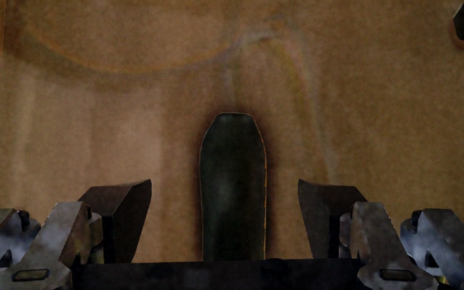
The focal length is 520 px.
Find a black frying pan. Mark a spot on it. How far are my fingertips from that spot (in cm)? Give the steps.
Where the fingertips would meet: at (224, 187), depth ≈ 18.6 cm
Black frying pan: at (227, 223), depth ≈ 22.5 cm
Forward = object depth − fingertip depth = 22.5 − 18.6 = 3.9 cm
Right of the fingertips ≈ 0.1 cm
Down from the fingertips ≈ 1.9 cm
Straight-line distance = √(forward² + right² + down²) = √(3.9² + 0.1² + 1.9²) = 4.3 cm
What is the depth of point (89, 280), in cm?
8.8
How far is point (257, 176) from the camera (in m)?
0.231
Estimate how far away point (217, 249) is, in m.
0.222
